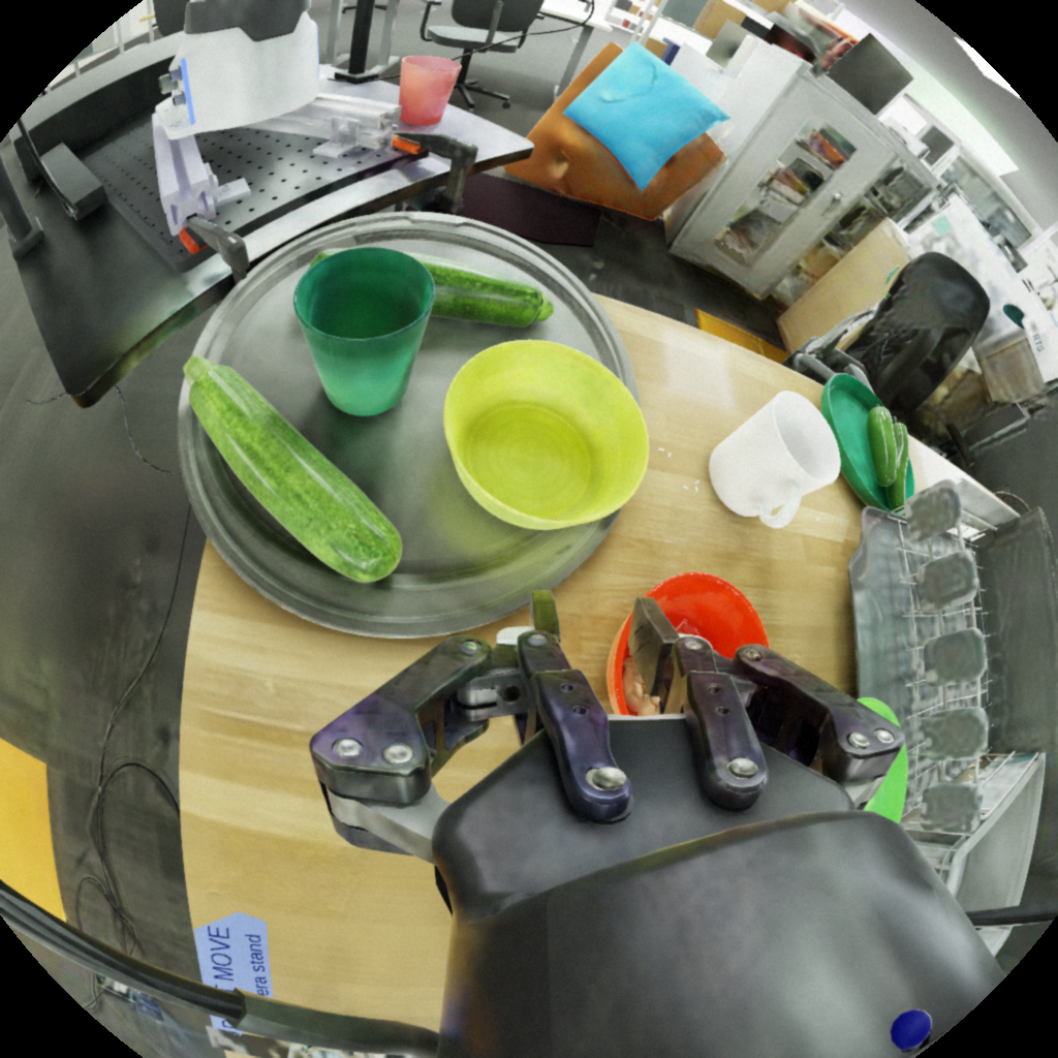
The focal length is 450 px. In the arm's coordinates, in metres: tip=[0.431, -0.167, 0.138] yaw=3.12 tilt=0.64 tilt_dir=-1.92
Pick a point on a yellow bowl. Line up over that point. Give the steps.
Yellow bowl: at (590, 447)
Going straight down, the gripper lands at: (525, 636)
Error right in the image: about 0.035 m
Error up in the image: about 0.127 m
Image right, in the arm's axes = (cos(yaw), sin(yaw)) = (cos(3.12), sin(3.12)) = (-1.000, 0.022)
Image up, in the arm's axes = (-sin(yaw), cos(yaw)) = (-0.022, -1.000)
Move = error right * image right + error up * image up = 0.035 * (-1.000, 0.022) + 0.127 * (-0.022, -1.000) = (-0.038, -0.126) m
New position = tip + move = (0.431, -0.167) + (-0.038, -0.126) = (0.393, -0.293) m
Length of the move = sqrt((-0.038)^2 + (-0.126)^2) = 0.132 m
Lined up before moving (within 0.02 m)? 0.132 >= 0.02, so no
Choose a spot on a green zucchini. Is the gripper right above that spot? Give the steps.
Green zucchini: at (342, 533)
Going straight down, the gripper lands at: (525, 636)
Error right in the image: about -0.105 m
Error up in the image: about 0.034 m
Image right, in the arm's axes = (cos(yaw), sin(yaw)) = (cos(3.12), sin(3.12)) = (-1.000, 0.022)
Image up, in the arm's axes = (-sin(yaw), cos(yaw)) = (-0.022, -1.000)
Move = error right * image right + error up * image up = -0.105 * (-1.000, 0.022) + 0.034 * (-0.022, -1.000) = (0.104, -0.036) m
New position = tip + move = (0.431, -0.167) + (0.104, -0.036) = (0.535, -0.203) m
Length of the move = sqrt(0.104^2 + (-0.036)^2) = 0.110 m
Lined up (within 0.02 m)? 0.110 >= 0.02, so no
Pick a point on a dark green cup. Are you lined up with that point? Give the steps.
Dark green cup: at (361, 369)
Going straight down, the gripper lands at: (525, 636)
Error right in the image: about -0.113 m
Error up in the image: about 0.116 m
Image right, in the arm's axes = (cos(yaw), sin(yaw)) = (cos(3.12), sin(3.12)) = (-1.000, 0.022)
Image up, in the arm's axes = (-sin(yaw), cos(yaw)) = (-0.022, -1.000)
Move = error right * image right + error up * image up = -0.113 * (-1.000, 0.022) + 0.116 * (-0.022, -1.000) = (0.110, -0.118) m
New position = tip + move = (0.431, -0.167) + (0.110, -0.118) = (0.541, -0.285) m
Length of the move = sqrt(0.110^2 + (-0.118)^2) = 0.161 m
Lined up (within 0.02 m)? 0.161 >= 0.02, so no
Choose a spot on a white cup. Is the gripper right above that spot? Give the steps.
White cup: at (759, 477)
Going straight down, the gripper lands at: (525, 636)
Error right in the image: about 0.148 m
Error up in the image: about 0.110 m
Image right, in the arm's axes = (cos(yaw), sin(yaw)) = (cos(3.12), sin(3.12)) = (-1.000, 0.022)
Image up, in the arm's axes = (-sin(yaw), cos(yaw)) = (-0.022, -1.000)
Move = error right * image right + error up * image up = 0.148 * (-1.000, 0.022) + 0.110 * (-0.022, -1.000) = (-0.150, -0.107) m
New position = tip + move = (0.431, -0.167) + (-0.150, -0.107) = (0.281, -0.274) m
Length of the move = sqrt((-0.150)^2 + (-0.107)^2) = 0.184 m
Lined up (within 0.02 m)? 0.184 >= 0.02, so no
